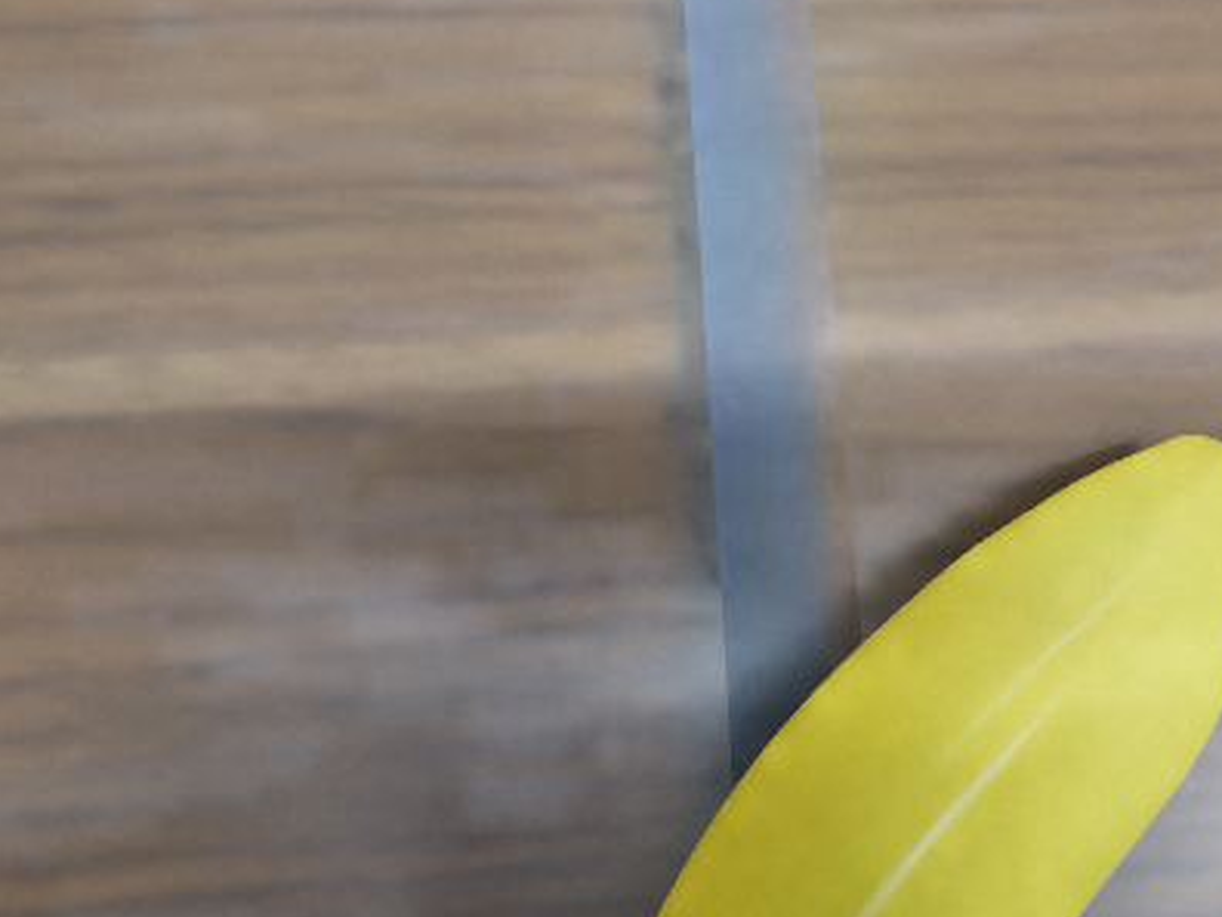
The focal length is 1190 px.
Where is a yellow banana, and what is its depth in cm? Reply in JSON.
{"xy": [881, 862], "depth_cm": 11.8}
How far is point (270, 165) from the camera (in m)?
0.17
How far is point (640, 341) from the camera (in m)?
0.16
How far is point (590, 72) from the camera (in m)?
0.17
